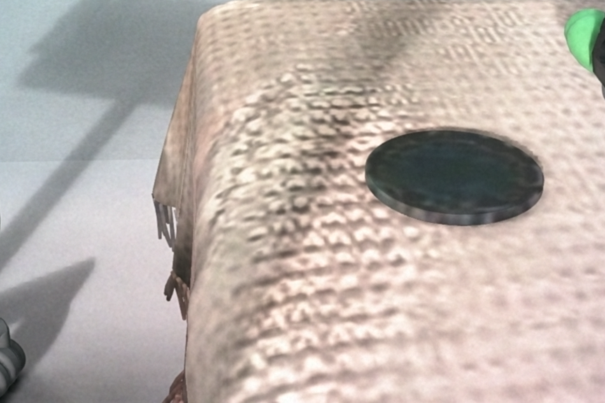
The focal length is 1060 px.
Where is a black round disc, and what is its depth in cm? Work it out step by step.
Position in the image: (441, 185)
Opposite edges: (364, 172), (543, 183)
Apparent size = sqrt((543 - 364)^2 + (183 - 172)^2) = 179 px
Physical size ≈ 5.8 cm
Depth = focal length * physical size / apparent size = 1060 * 5.8 / 179 = 34.3 cm
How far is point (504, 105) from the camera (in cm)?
40.3
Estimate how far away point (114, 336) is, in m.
1.48
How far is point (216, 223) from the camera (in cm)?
33.6
